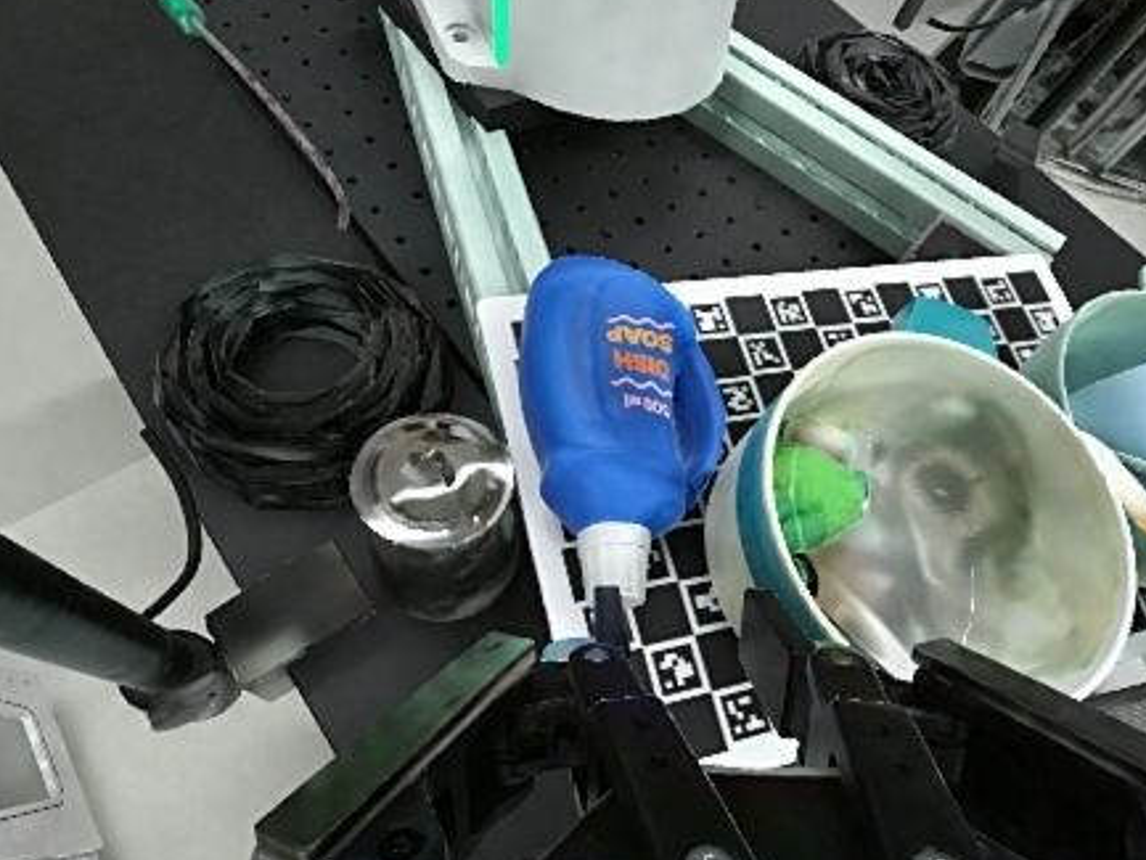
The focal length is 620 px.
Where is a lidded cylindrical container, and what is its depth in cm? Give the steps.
Location: (395, 488)
Endpoints: (349, 481), (512, 481)
Size in pixels = 512 - 349 = 163 px
Physical size: about 5.5 cm
Distance = focal length * physical size / size in pixels = 620 * 5.5 / 163 = 20.9 cm
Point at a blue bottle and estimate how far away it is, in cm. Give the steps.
Location: (583, 361)
Endpoints: (518, 398), (722, 398)
Size in pixels = 722 - 518 = 204 px
Physical size: about 7.4 cm
Distance = focal length * physical size / size in pixels = 620 * 7.4 / 204 = 22.5 cm
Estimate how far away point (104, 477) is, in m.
1.044
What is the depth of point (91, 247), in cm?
31.6
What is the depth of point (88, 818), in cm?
79.1
